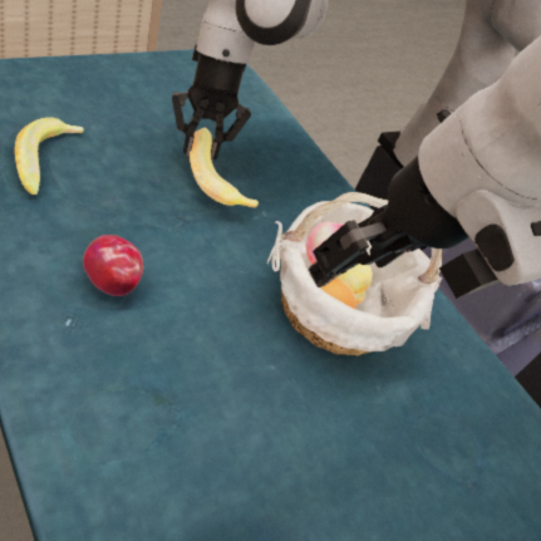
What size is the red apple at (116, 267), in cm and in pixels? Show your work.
Real span ≈ 8.5 cm
Edge pixels: (86, 247), (139, 282)
Apparent span = sqrt((139 - 86)^2 + (282 - 247)^2) = 64 px
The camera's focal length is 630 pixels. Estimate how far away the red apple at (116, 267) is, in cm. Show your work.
Distance = focal length * real span / apparent span = 630 * 8.5 / 64 = 83.7 cm
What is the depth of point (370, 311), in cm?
94.3
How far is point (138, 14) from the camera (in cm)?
159.7
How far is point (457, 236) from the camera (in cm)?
48.1
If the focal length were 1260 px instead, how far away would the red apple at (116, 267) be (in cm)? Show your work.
Distance = focal length * real span / apparent span = 1260 * 8.5 / 64 = 167.3 cm
